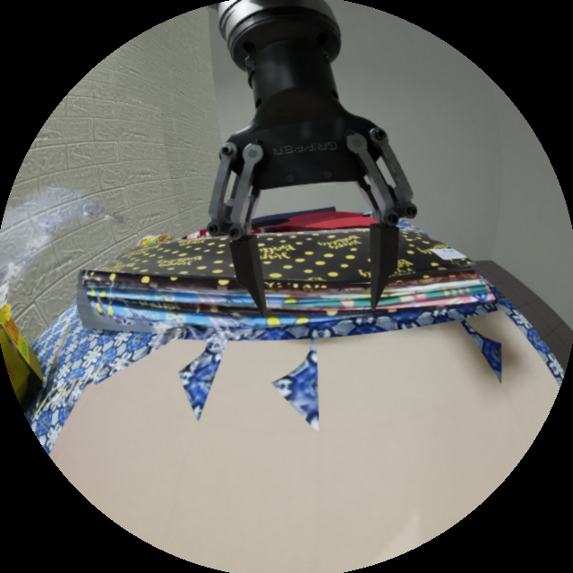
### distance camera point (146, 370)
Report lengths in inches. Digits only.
5.2

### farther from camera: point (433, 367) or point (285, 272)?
point (285, 272)

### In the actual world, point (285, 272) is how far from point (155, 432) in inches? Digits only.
6.4

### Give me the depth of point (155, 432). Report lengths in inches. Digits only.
3.3

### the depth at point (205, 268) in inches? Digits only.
7.1

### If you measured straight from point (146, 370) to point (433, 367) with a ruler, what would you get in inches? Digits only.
8.7

